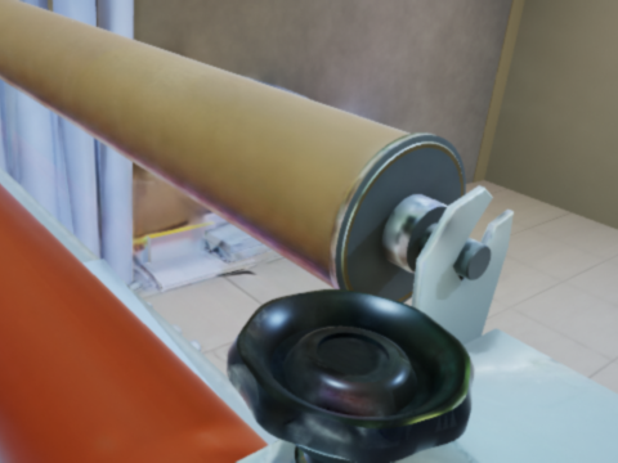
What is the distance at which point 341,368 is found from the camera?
7.72 inches

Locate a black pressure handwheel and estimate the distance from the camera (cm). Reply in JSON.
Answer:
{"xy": [294, 365], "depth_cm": 19.6}

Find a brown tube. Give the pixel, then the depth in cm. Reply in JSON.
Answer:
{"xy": [196, 116], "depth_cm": 37.0}

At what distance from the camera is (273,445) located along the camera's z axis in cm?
23.9

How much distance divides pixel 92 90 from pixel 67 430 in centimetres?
24.9

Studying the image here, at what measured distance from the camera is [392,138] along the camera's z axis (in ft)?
0.977

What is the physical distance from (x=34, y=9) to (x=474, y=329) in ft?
1.745

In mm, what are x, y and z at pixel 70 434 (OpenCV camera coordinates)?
(-122, 103, 320)

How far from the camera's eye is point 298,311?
0.725 feet

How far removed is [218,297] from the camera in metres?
2.330

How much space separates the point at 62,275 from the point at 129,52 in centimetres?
16.8

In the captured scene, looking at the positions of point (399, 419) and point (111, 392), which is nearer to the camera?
point (399, 419)

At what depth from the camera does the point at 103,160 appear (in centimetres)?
212.1

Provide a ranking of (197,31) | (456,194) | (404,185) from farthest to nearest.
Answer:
(197,31), (456,194), (404,185)

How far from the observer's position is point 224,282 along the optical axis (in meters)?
2.440

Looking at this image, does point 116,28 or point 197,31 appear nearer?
point 116,28

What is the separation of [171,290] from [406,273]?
210.6cm

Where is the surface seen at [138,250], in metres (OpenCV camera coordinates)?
(-0.662, 0.072, 2.446)

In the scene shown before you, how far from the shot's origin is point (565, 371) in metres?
0.302
